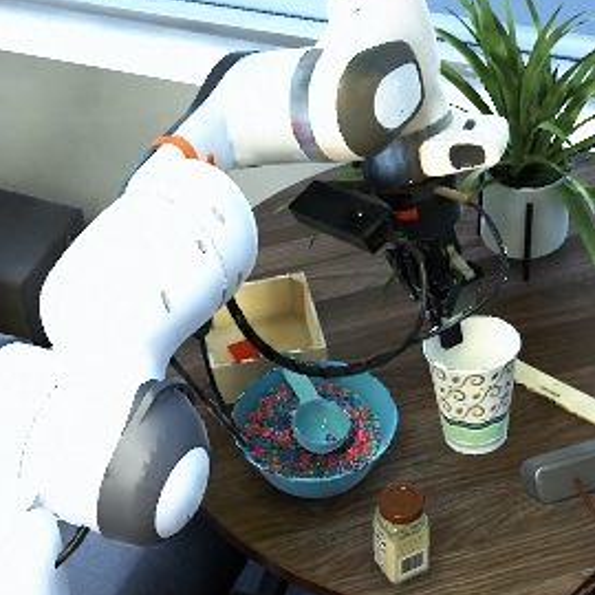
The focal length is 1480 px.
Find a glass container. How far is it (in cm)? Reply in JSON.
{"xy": [402, 554], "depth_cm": 145.2}
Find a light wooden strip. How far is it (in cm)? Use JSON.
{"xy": [569, 395], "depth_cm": 161.7}
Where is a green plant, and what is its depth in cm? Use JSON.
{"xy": [512, 197], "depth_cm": 167.9}
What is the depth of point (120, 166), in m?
2.703
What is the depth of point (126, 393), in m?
1.015
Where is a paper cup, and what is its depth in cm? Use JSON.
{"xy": [483, 375], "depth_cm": 135.5}
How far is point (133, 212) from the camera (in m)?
1.038
